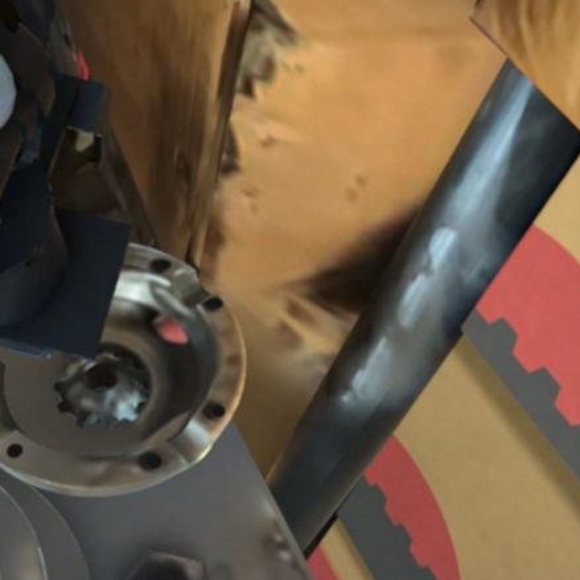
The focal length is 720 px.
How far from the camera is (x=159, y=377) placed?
457 millimetres

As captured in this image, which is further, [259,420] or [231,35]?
[259,420]

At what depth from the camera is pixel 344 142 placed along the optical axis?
622mm

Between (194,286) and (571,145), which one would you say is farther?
(571,145)

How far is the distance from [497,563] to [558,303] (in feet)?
0.835

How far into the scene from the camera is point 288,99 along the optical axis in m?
0.562

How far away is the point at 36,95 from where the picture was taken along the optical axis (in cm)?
20.9

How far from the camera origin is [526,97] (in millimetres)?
511

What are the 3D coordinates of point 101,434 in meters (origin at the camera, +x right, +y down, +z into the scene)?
(-0.111, 0.085, 0.425)

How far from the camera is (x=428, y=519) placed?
68.4cm

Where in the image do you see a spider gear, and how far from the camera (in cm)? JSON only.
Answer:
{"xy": [78, 404], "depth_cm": 42.8}

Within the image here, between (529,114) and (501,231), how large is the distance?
0.103 m

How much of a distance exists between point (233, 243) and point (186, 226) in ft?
0.156

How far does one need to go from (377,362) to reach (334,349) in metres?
0.193

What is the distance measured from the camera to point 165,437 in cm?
41.9

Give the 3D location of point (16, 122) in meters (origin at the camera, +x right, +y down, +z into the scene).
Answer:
(-0.082, -0.050, 0.209)

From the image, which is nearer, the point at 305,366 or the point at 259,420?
the point at 305,366

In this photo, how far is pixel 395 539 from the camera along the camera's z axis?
0.746m
